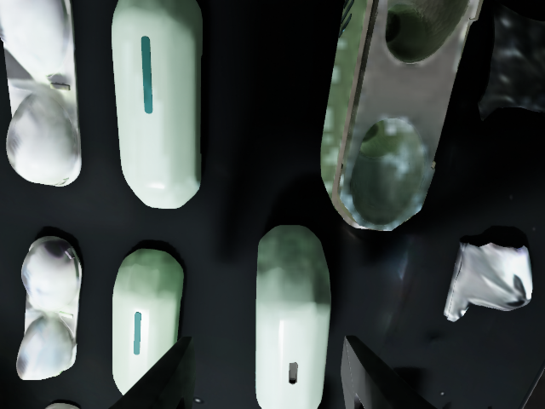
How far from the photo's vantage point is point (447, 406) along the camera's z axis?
0.485 ft

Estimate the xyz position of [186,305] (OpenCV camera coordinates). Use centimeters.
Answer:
(-3.0, 3.5, 12.7)

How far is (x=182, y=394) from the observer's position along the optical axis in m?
0.087

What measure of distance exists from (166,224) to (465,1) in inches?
3.69

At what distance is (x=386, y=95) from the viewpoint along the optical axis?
0.226 ft

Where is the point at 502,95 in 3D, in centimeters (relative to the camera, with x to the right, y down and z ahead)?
(6.1, -2.9, 9.7)

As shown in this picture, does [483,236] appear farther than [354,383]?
Yes

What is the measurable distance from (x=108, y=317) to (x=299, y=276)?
0.076 m

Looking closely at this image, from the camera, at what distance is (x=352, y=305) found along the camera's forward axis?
5.04 inches

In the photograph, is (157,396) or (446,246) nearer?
(157,396)

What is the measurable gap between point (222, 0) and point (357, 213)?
62 mm

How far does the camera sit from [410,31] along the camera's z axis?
7.7 cm

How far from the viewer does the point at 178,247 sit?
0.388ft

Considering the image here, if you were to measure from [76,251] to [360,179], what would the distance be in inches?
3.65

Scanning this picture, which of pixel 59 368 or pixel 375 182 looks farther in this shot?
pixel 59 368

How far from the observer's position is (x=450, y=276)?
0.124 metres

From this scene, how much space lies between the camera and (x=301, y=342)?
0.313 feet
